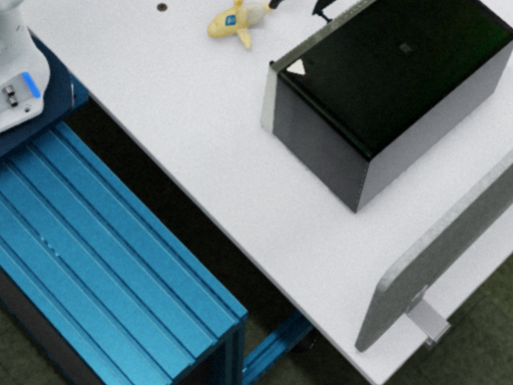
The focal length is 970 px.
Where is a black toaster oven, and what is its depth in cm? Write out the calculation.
Location: (409, 42)
Endpoints: (314, 5), (446, 133)
Span in the image = √((446 − 314)² + (133 − 5)²) = 184 px
Physical span ≈ 31.7 cm
Distance = focal length × physical span / span in the image = 970 × 31.7 / 184 = 167.1 cm
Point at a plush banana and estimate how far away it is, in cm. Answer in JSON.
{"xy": [239, 21], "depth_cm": 174.7}
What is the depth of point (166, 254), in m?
1.554
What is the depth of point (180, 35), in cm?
177.8
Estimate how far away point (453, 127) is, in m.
1.733
